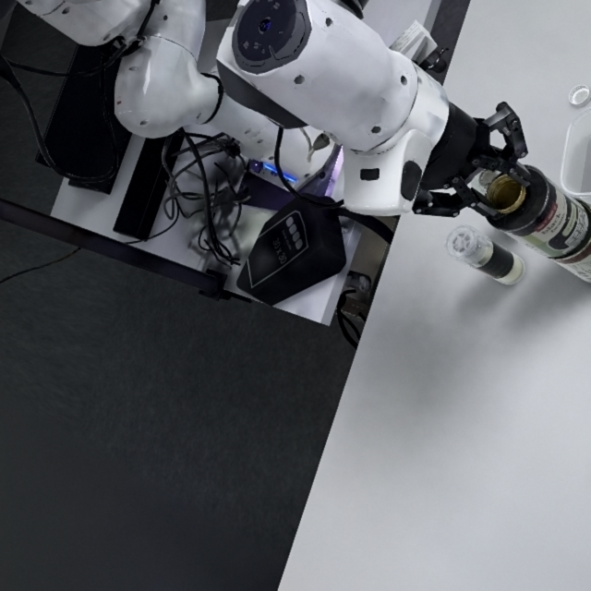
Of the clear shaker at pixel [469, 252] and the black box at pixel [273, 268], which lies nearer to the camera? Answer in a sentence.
Weighing the clear shaker at pixel [469, 252] against the black box at pixel [273, 268] for camera distance, the nearer is the clear shaker.
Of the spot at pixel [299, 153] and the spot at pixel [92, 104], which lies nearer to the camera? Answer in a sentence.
Weighing the spot at pixel [299, 153] against the spot at pixel [92, 104] for camera distance, the nearer is the spot at pixel [299, 153].
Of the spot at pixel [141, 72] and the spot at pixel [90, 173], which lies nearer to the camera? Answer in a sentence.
Weighing the spot at pixel [141, 72] against the spot at pixel [90, 173] for camera distance, the nearer is the spot at pixel [141, 72].
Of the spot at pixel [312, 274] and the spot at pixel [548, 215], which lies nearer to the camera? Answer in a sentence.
Weighing the spot at pixel [312, 274] against the spot at pixel [548, 215] for camera distance, the nearer is the spot at pixel [548, 215].
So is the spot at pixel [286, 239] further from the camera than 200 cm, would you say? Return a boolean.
false
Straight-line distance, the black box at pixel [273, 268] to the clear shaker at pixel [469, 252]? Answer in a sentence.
A straight line from the black box at pixel [273, 268] to the clear shaker at pixel [469, 252] would be 41 cm long.
